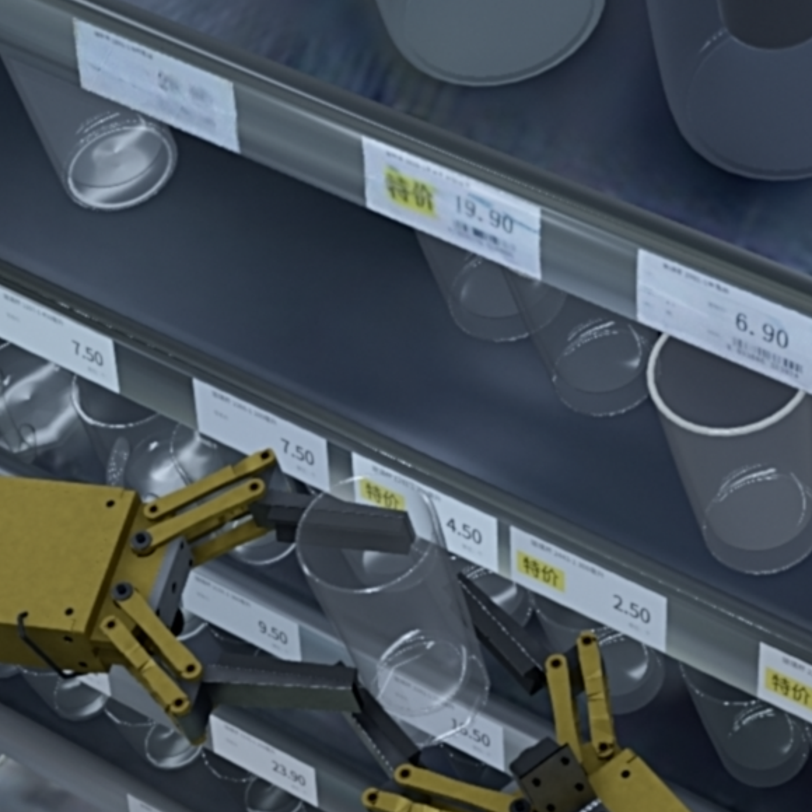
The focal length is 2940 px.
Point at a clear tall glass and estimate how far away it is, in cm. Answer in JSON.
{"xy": [389, 527], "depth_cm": 136.6}
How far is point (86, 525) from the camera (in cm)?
140.8
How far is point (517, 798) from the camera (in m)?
1.327
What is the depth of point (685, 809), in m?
1.307
